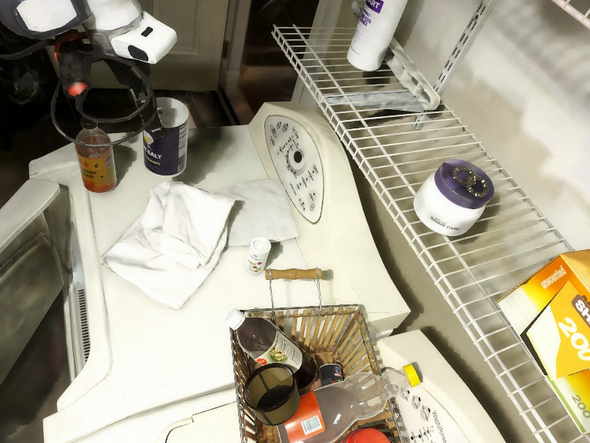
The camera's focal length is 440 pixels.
(1) How far from the camera would you say the white bottle at (387, 12) is (centimetres)? Round it. Return JSON.
Solution: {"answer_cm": 87}
(2) Between the white bottle at (387, 12) and the dark bottle at (258, 334), what's the distance (centimetres)? Round it. Return JSON.
Solution: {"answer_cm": 66}
(3) Hey, which is nearer the camera, the spot at pixel (359, 6) or the white cloth at (170, 226)? Return JSON.
Solution: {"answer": "white cloth at (170, 226)"}
(4) Which of these two is further from the camera: the spot at pixel (479, 209), the spot at pixel (523, 56)? Return JSON.
Solution: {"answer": "spot at pixel (523, 56)"}
